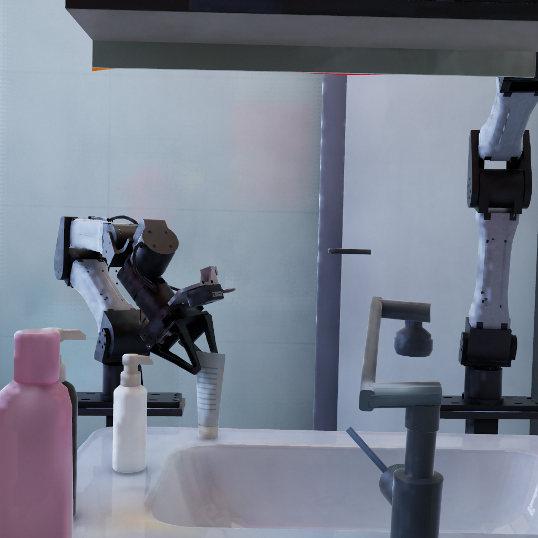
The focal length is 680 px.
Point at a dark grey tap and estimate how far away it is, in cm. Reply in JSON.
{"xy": [409, 499], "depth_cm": 62.3}
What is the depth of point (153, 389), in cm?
207.9
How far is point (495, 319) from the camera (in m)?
1.11
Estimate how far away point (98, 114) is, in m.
2.04
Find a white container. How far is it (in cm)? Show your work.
Location: (204, 384)
Opposite edges: (210, 352), (210, 439)
Size in pixels = 439 − 352 = 87 px
Actual size ≈ 12.8 cm
Distance = focal length × actual size / size in pixels = 680 × 12.8 / 87 = 100.0 cm
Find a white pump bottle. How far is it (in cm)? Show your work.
Location: (124, 436)
Opposite edges: (129, 472), (130, 387)
Size in pixels = √((130 − 129)² + (472 − 387)²) = 85 px
Actual size ≈ 10.7 cm
Distance = focal length × actual size / size in pixels = 680 × 10.7 / 85 = 85.6 cm
